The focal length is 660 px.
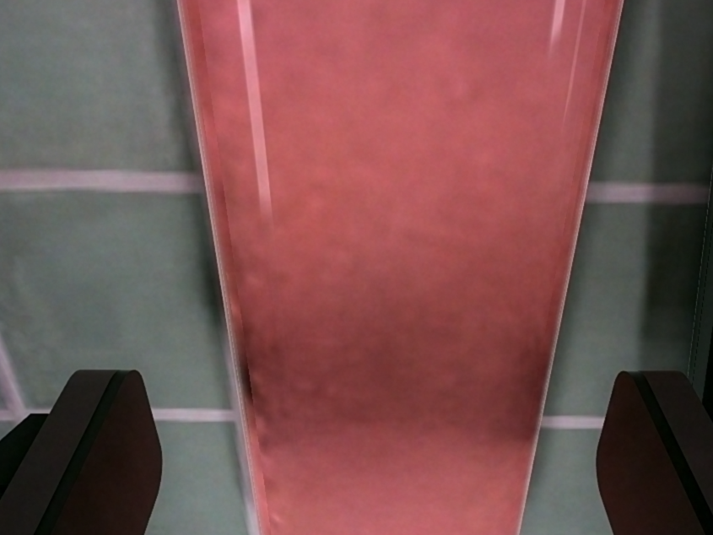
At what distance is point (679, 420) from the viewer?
0.241 feet

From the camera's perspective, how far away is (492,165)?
2.73 inches

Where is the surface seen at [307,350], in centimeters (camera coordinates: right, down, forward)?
(-0.6, 1.1, 8.5)

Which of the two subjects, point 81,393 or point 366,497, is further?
point 366,497

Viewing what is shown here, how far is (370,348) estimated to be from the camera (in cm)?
8.4

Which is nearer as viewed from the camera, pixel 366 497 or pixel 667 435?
pixel 667 435

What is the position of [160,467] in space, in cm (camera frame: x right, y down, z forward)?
(-2.7, 2.8, 9.5)

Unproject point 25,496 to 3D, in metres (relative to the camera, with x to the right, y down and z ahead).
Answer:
(-0.033, 0.023, 0.068)

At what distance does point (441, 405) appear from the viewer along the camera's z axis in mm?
90

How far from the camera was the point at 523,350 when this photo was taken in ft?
0.276

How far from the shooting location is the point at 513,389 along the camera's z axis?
0.288 ft

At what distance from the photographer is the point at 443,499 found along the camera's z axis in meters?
0.101

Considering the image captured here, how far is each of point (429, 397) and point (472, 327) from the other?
1.3cm

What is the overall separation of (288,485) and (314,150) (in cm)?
5.5

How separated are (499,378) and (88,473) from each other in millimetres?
50

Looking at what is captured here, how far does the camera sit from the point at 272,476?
100 mm

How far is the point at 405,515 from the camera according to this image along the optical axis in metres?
0.103

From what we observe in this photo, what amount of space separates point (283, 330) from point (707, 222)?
6.3 centimetres

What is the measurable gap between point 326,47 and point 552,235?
0.107 feet
